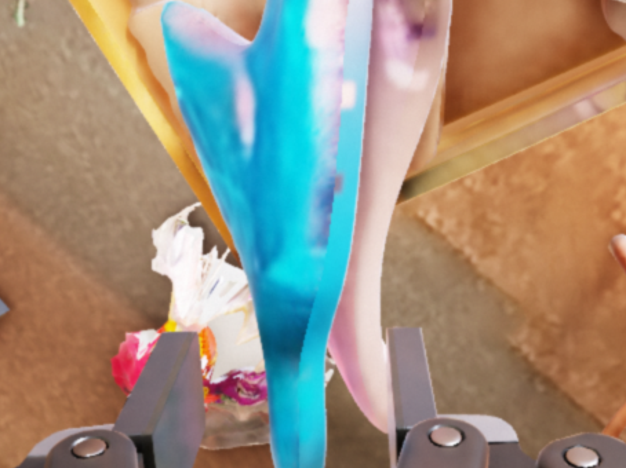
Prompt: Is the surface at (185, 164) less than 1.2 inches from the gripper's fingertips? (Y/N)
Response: N.

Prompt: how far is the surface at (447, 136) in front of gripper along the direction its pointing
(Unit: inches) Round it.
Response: Approximately 4 inches.

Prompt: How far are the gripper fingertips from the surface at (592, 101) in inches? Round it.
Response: About 4 inches.

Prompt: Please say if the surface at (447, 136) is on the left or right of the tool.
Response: Right!

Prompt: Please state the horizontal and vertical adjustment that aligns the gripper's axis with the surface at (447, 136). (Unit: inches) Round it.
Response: Right by 2 inches, up by 1 inch.

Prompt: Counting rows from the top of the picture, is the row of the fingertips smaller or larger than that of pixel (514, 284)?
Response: The row number is larger for the fingertips.

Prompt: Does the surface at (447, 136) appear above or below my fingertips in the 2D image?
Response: The surface at (447, 136) appears above the fingertips in the 2D image.

